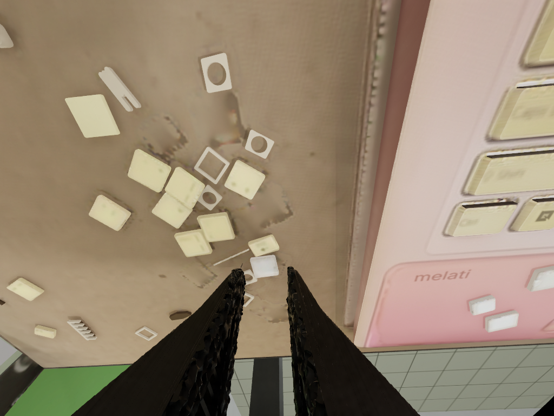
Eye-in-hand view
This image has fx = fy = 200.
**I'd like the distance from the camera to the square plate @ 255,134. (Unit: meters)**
Maybe 0.078 m.

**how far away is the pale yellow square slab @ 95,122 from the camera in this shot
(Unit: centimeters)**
7.6 cm, roughly.

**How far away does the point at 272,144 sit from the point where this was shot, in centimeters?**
8.0 cm, roughly.

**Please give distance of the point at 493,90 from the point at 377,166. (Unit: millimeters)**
It comes to 37 mm.

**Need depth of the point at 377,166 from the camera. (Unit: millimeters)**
Looks like 85 mm.

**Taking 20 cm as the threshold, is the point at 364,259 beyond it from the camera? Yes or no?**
no

